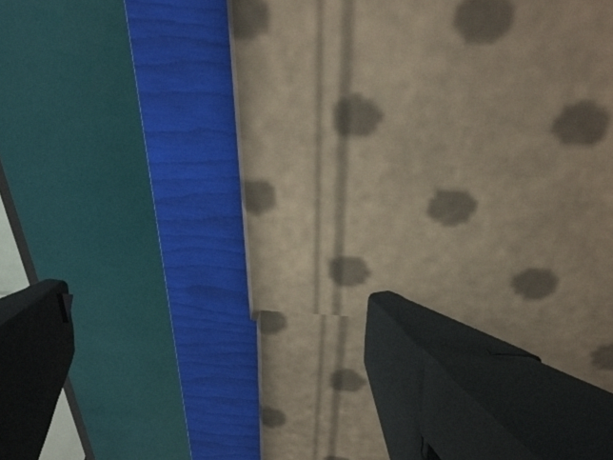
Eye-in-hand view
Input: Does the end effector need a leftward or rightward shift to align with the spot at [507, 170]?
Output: right
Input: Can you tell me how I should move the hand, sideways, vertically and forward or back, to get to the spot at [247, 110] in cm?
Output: right by 1 centimeter, up by 3 centimeters and forward by 3 centimeters
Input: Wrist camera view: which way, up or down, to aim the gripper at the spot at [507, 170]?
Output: up
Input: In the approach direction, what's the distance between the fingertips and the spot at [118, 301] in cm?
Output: ~19 centimeters
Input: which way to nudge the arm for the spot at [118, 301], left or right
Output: left
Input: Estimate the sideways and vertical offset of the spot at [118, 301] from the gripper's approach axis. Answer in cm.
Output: left by 5 centimeters and down by 8 centimeters
